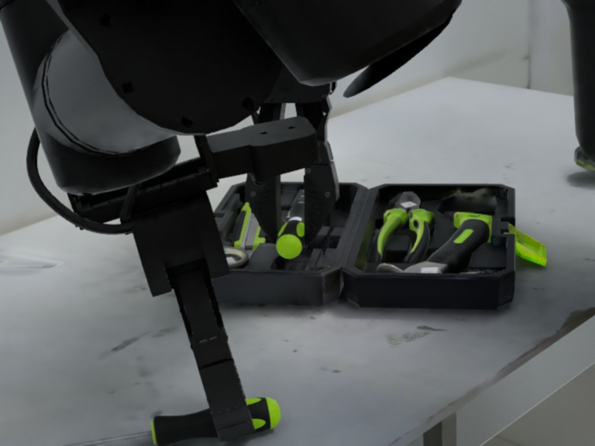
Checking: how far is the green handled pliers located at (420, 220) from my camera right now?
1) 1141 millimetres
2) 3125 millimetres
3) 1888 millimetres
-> 1) 1141 millimetres
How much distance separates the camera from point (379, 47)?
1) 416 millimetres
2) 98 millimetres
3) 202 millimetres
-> 1) 416 millimetres
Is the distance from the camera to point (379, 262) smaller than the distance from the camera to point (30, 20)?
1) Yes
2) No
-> 2) No
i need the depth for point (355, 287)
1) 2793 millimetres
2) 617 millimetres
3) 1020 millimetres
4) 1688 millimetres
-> 3) 1020 millimetres
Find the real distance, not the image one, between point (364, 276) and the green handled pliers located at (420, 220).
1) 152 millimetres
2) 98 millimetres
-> 1) 152 millimetres
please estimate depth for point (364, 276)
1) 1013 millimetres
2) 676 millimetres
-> 1) 1013 millimetres
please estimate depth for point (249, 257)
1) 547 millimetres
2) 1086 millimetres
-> 2) 1086 millimetres
